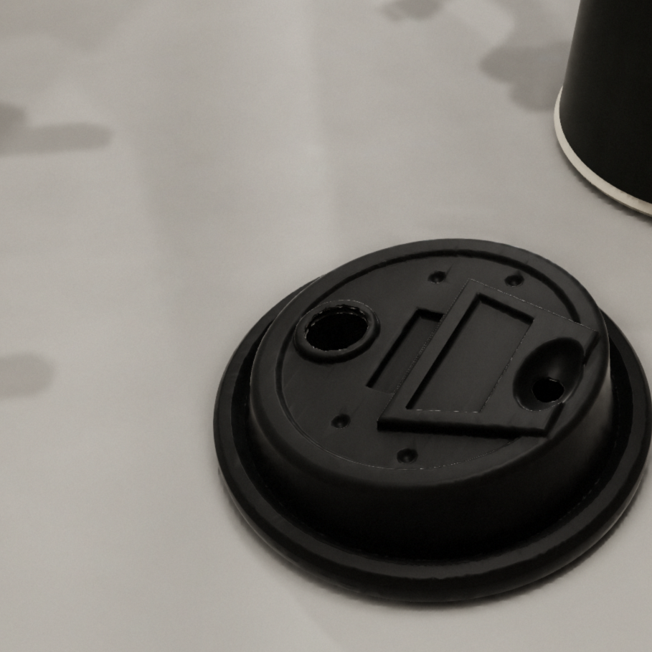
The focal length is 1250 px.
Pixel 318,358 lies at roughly 25.2 centimeters from the camera.
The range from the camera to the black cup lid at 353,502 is 22.9 centimeters.
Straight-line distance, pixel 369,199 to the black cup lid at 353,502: 10.4 centimeters.
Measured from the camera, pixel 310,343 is 27.9 centimeters away.
